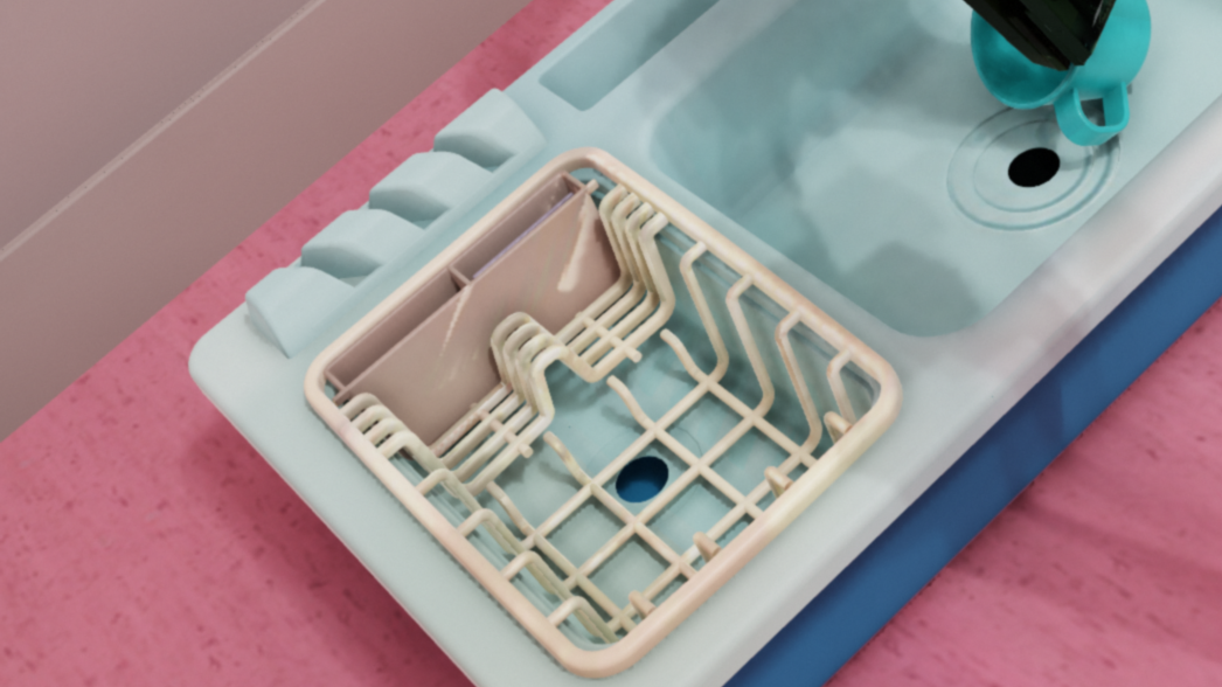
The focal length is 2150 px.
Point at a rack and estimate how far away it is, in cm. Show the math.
Position in the image: (409, 368)
Edge pixels: (443, 545), (747, 254)
Size in pixels = √((747 - 443)² + (545 - 254)²) = 421 px
Actual size ≈ 14.3 cm
Depth = focal length × actual size / size in pixels = 2150 × 14.3 / 421 = 73.0 cm
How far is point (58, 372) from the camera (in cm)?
207.3
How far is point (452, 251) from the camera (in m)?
0.796
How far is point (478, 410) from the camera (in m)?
0.794
